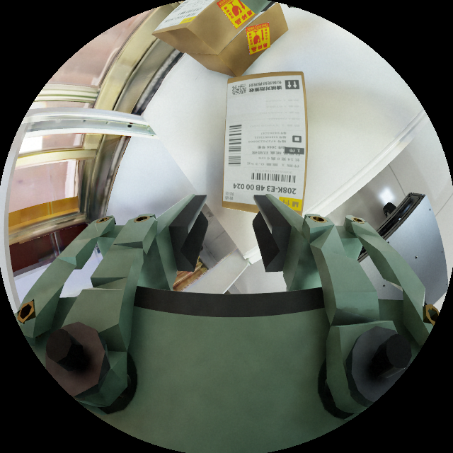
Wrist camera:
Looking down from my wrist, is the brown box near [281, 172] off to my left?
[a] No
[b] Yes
[a] No

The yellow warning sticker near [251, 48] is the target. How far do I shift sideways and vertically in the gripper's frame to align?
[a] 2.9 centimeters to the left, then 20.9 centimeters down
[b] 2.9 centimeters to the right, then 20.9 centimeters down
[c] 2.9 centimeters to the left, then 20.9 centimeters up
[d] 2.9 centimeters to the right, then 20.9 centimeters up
[d] 2.9 centimeters to the right, then 20.9 centimeters up

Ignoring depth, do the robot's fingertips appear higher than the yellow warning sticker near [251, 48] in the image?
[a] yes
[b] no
[b] no

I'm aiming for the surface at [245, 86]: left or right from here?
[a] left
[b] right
[b] right

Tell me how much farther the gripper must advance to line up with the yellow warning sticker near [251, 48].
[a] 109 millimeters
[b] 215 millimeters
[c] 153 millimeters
[a] 109 millimeters

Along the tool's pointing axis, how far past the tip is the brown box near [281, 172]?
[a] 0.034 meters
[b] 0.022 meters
[a] 0.034 meters

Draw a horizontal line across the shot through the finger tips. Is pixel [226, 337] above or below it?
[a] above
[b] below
[b] below

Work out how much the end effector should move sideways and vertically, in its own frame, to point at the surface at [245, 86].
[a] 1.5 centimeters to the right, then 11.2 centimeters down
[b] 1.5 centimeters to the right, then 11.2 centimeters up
[b] 1.5 centimeters to the right, then 11.2 centimeters up

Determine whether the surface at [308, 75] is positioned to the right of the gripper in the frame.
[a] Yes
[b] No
[a] Yes

